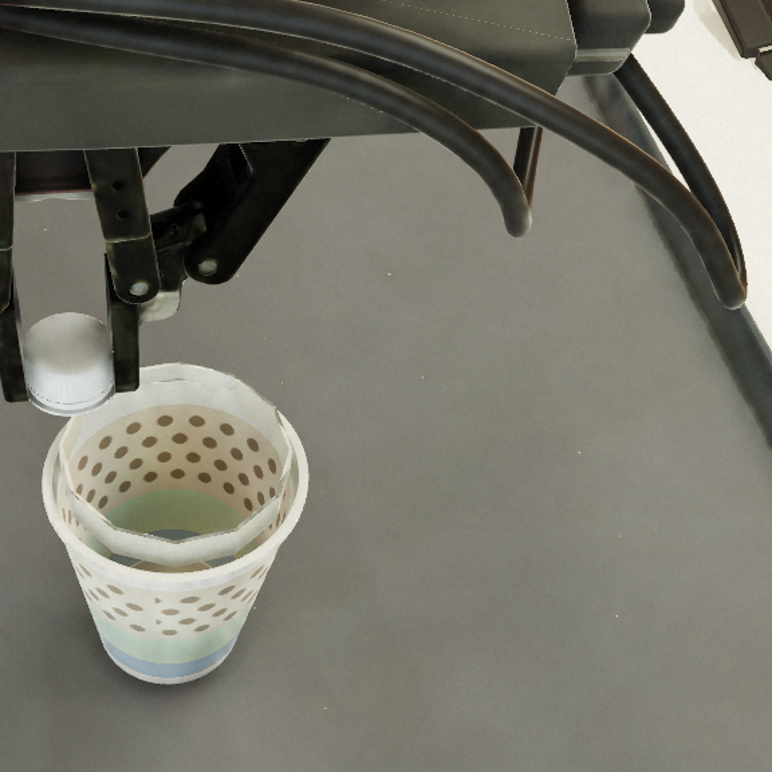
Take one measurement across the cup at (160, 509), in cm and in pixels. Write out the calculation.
Physical size ≈ 10.8 cm
Edge pixels: (97, 631), (230, 374)
Apparent size = √((230 − 97)² + (631 − 374)²) = 289 px
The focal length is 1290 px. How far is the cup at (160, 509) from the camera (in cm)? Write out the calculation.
Distance = focal length × physical size ÷ apparent size = 1290 × 10.8 ÷ 289 = 48.2 cm
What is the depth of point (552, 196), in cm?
74.0
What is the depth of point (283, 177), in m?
0.319
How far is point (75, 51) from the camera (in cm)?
18.1
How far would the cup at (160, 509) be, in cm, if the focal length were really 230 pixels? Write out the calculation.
Distance = focal length × physical size ÷ apparent size = 230 × 10.8 ÷ 289 = 8.6 cm
